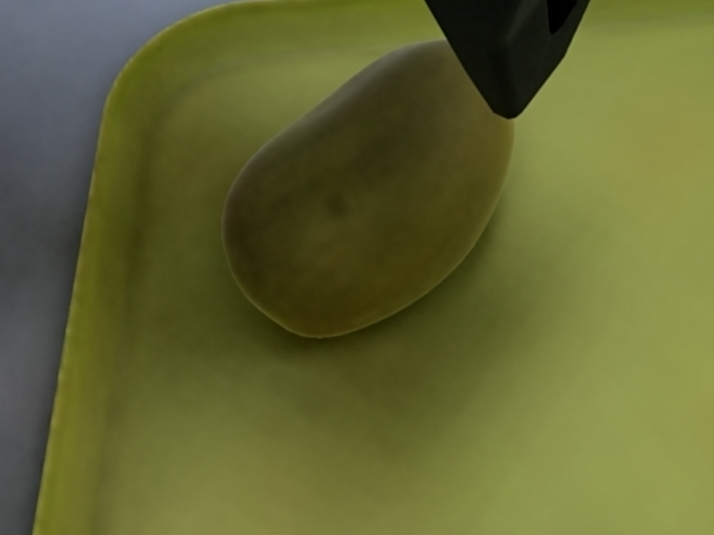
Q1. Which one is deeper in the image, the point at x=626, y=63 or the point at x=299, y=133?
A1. point at x=626, y=63

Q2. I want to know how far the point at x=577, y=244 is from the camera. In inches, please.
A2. 8.7

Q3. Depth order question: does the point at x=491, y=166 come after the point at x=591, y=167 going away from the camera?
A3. no

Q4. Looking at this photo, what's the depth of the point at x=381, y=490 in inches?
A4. 7.8

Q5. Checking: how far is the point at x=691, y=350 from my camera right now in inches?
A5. 8.0

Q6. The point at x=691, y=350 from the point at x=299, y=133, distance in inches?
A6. 3.4

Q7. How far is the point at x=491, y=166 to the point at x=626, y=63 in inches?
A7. 2.6

